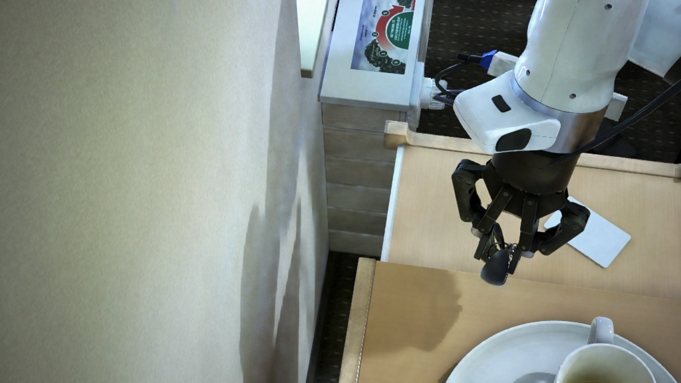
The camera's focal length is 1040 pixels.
Q: Find the distance between the surface at (664, 201) and the camera. Answer in inches. Answer in JSON.
A: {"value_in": 48.0}
Q: Find the distance between the surface at (617, 185) and the camera. Answer in inches. Answer in JSON.
A: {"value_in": 48.5}
Q: Find the distance between the surface at (224, 199) and the camera. Answer in inches. Answer in JSON.
A: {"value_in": 34.3}
Q: Find the distance between the surface at (253, 274) and the camera. Answer in inches. Answer in JSON.
A: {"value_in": 41.8}
Q: Find the distance between the surface at (267, 219) and the camera. Answer in inches. Answer in JSON.
A: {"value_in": 43.7}
Q: Find the distance between the surface at (273, 15) and the camera. Answer in inches. Answer in JSON.
A: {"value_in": 39.4}
Q: What is the distance between the surface at (617, 185) and the surface at (267, 219), measured point to point? Answer in inches. Answer in JSON.
A: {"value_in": 16.7}
